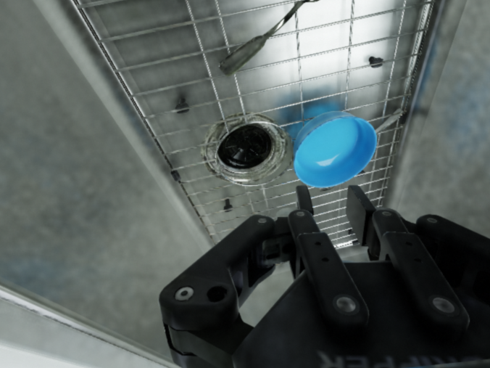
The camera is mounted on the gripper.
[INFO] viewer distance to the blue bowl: 0.40 metres
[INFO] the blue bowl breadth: 0.12 metres
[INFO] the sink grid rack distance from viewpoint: 0.31 metres
